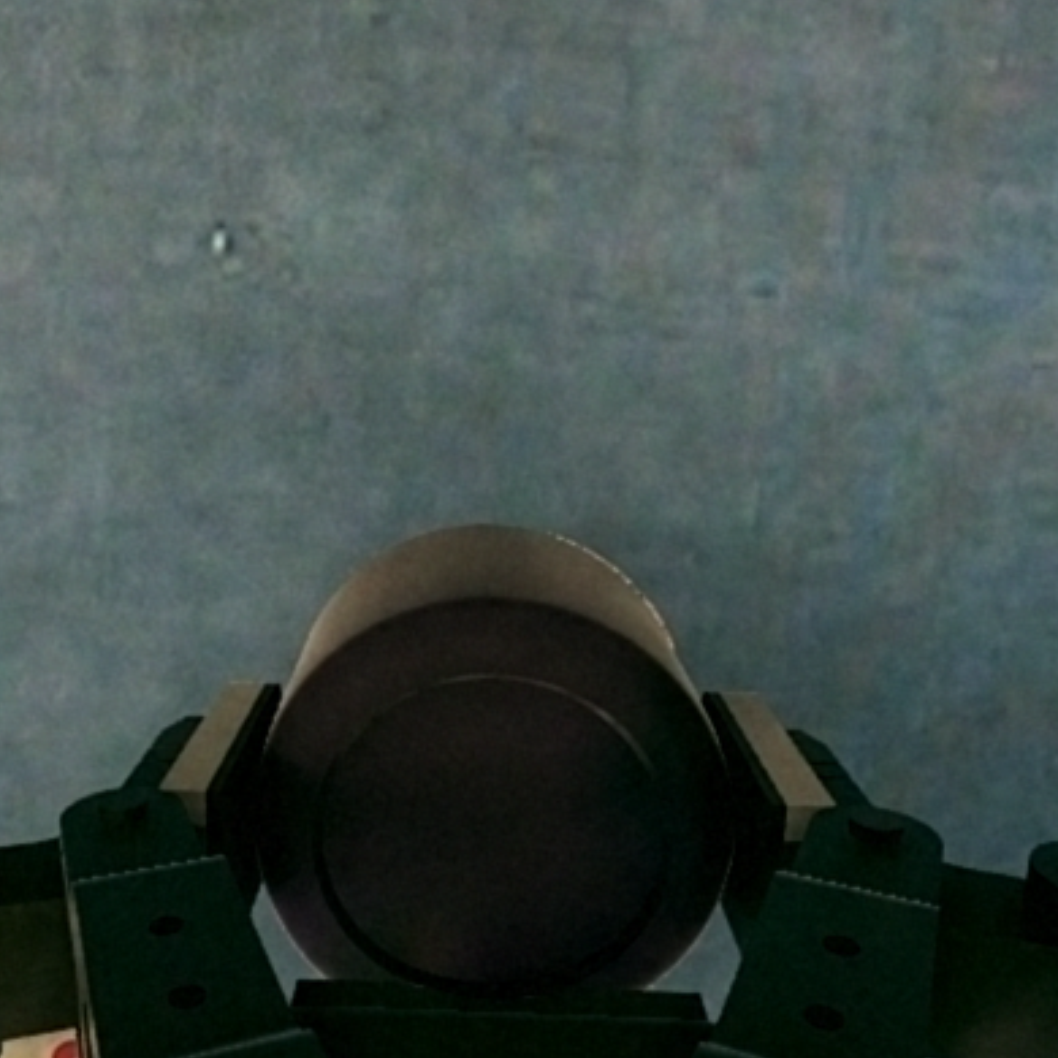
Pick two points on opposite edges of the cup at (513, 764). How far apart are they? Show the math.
True span ≈ 5.4 cm
Endpoints: (268, 731), (735, 795)
Span in the image = √((735 − 268)² + (795 − 731)²) = 471 px
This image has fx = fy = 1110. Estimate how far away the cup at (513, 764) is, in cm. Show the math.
Depth = focal length × true span ÷ span in the image = 1110 × 5.4 ÷ 471 = 12.7 cm
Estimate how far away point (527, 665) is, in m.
0.12
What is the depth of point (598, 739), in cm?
12.6
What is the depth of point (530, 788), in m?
0.13
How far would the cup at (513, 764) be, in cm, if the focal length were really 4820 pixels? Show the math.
Depth = focal length × true span ÷ span in the image = 4820 × 5.4 ÷ 471 = 55.3 cm
